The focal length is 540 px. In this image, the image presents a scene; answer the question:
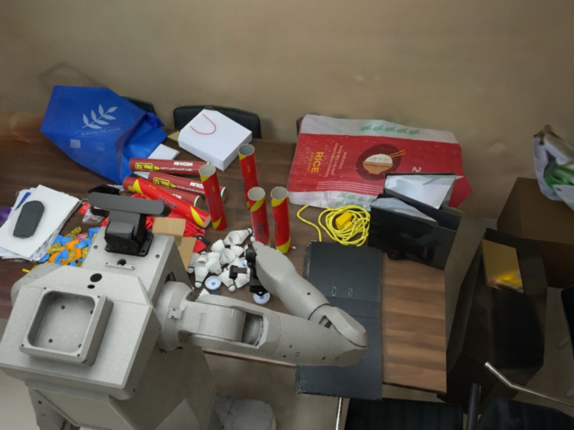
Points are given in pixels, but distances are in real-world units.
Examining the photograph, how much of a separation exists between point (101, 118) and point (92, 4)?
0.55 meters

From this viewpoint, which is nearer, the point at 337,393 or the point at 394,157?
the point at 337,393

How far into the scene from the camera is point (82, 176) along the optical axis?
7.781ft

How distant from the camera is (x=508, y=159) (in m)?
2.69

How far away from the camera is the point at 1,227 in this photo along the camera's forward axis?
2.17m

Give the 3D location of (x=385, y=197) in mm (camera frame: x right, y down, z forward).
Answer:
(348, -61, 1915)

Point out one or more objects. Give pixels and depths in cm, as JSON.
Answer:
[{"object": "yellow cord", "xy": [347, 217], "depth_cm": 215.0}, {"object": "blue shopping bag", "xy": [88, 139], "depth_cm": 220.9}]

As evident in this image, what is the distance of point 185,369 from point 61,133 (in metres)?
1.29

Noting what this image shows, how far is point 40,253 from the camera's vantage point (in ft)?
6.93

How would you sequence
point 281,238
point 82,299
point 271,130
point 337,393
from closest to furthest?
point 82,299, point 337,393, point 281,238, point 271,130

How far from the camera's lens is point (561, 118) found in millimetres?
2430

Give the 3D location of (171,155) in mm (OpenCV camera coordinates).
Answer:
(-516, -264, 2410)

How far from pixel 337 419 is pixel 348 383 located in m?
0.16

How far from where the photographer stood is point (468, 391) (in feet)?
7.42

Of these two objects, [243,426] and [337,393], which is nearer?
[337,393]

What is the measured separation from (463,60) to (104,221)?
1.63 m

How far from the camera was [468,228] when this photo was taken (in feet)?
9.97

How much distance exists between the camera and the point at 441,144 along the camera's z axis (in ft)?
7.78
